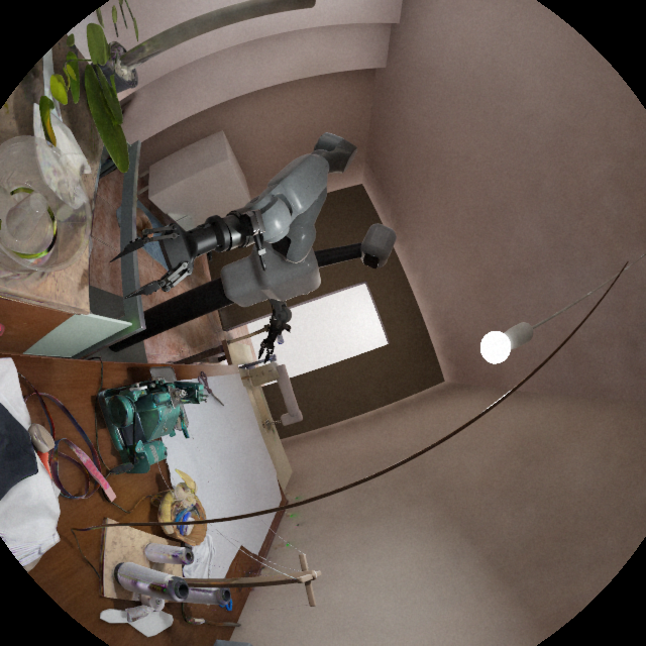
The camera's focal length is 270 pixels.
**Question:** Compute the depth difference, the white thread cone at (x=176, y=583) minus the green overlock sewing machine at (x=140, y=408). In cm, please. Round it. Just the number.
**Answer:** -22

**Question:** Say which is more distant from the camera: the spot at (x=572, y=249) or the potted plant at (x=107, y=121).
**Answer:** spot at (x=572, y=249)

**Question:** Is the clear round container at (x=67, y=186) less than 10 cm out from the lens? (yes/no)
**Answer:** no

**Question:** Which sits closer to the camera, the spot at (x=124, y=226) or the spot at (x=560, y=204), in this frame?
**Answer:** spot at (x=124, y=226)

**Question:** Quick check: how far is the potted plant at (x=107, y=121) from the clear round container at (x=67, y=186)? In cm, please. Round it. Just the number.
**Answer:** 19

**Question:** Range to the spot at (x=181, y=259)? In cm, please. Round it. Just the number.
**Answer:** 38

